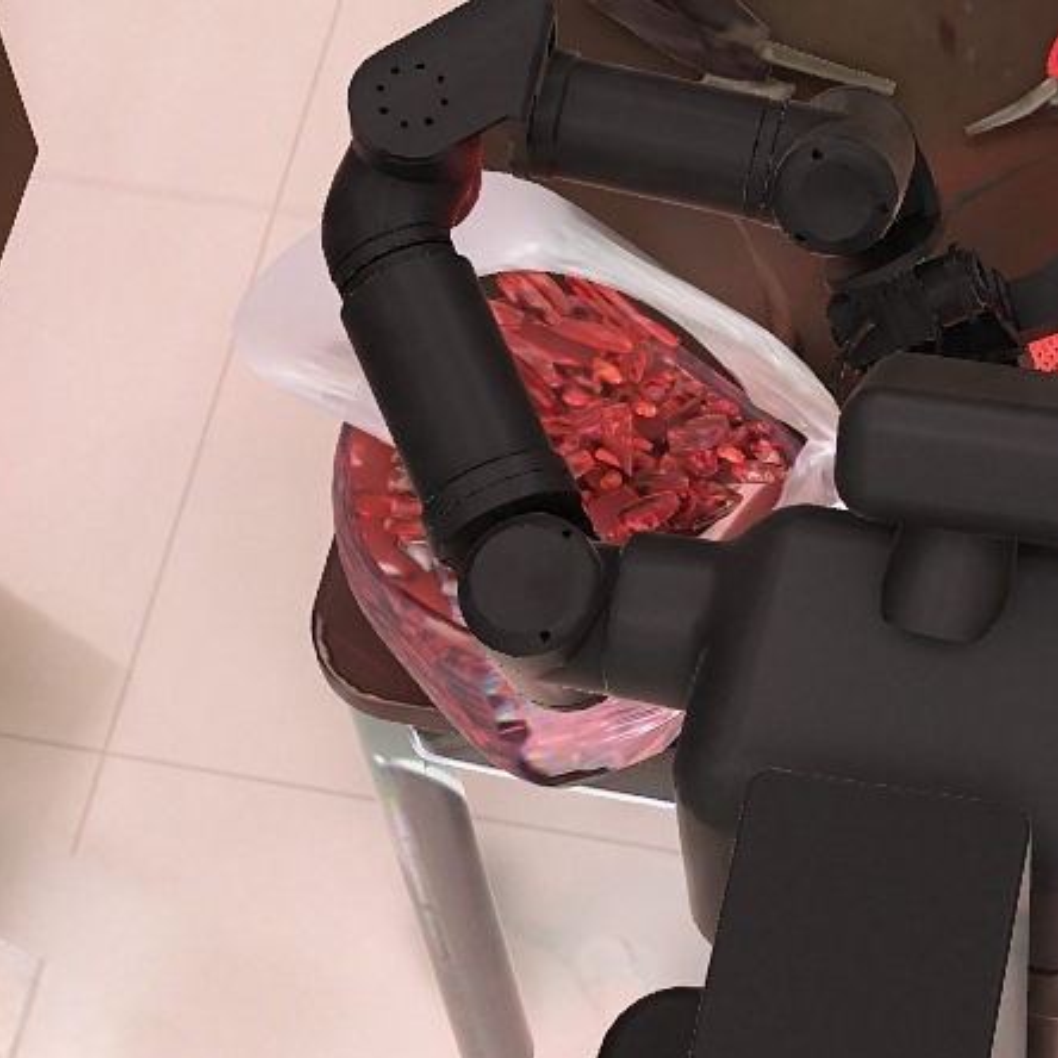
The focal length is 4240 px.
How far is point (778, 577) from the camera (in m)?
2.37
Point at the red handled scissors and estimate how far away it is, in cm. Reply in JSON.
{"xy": [1042, 96], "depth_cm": 311.8}
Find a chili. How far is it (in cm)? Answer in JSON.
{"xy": [682, 437], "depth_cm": 286.1}
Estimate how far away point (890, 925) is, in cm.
216.9
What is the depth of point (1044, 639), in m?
2.33
